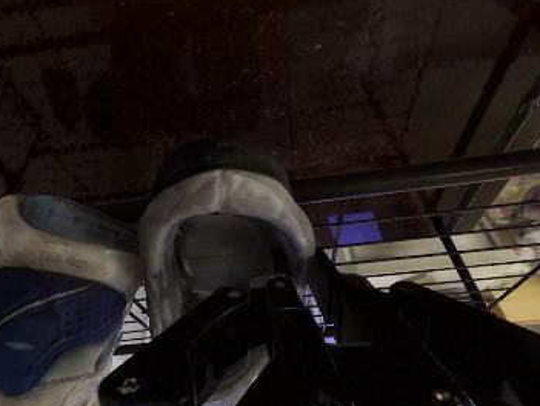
The sneaker seen at (x=74, y=294): more than 20 centimeters from the lens or not? Write 1 for yes and 0 for no.
0
Guess how far the black shoe rack seen at (x=366, y=180) is from the lens.
Roughly 18.3 centimeters from the viewpoint.
How big is the depth gap between the surface at (x=116, y=246) and the surface at (x=157, y=234)?
The surface at (x=116, y=246) is 2.0 centimeters farther back.
